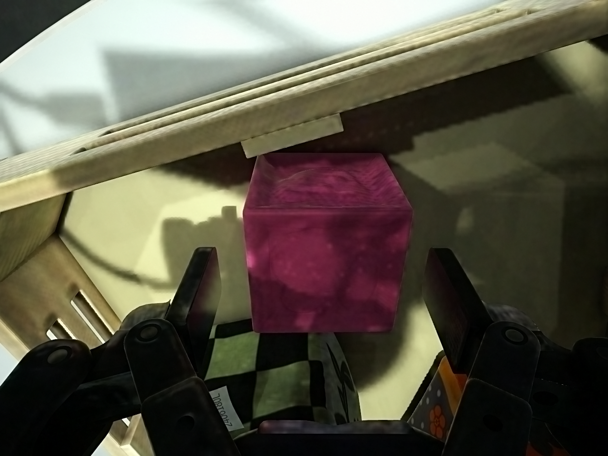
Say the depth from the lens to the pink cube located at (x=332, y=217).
about 0.119 m
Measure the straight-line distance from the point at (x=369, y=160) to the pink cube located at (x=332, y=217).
about 0.051 m
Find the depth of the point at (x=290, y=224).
about 0.122 m
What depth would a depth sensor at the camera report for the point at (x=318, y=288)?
about 0.135 m
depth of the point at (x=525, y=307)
about 0.208 m
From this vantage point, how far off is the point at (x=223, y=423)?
about 0.069 m
